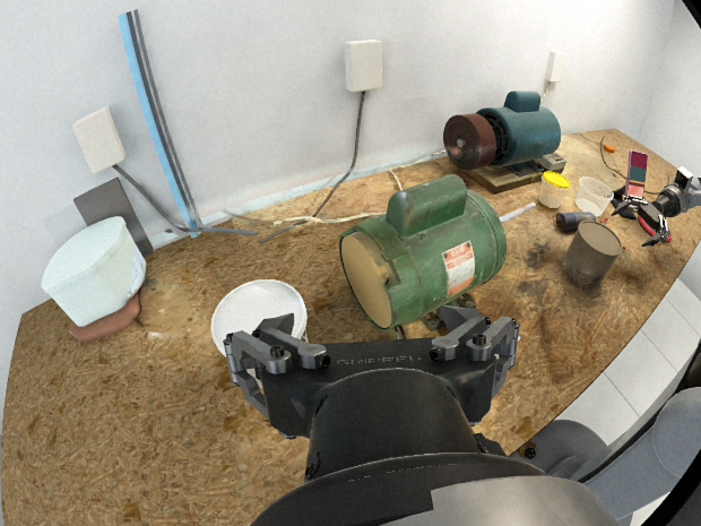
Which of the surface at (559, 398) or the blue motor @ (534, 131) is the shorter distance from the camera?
That would be the surface at (559, 398).

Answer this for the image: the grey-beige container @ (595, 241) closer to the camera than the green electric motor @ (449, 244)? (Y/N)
N

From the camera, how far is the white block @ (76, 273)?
It's roughly 459 millimetres from the lens.

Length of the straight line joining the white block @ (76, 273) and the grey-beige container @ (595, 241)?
I get 978 millimetres.

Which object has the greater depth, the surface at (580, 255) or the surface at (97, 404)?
The surface at (580, 255) is the farther one.

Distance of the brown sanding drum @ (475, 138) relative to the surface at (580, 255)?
About 356 millimetres apart.

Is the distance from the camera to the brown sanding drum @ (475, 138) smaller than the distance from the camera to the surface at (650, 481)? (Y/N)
N

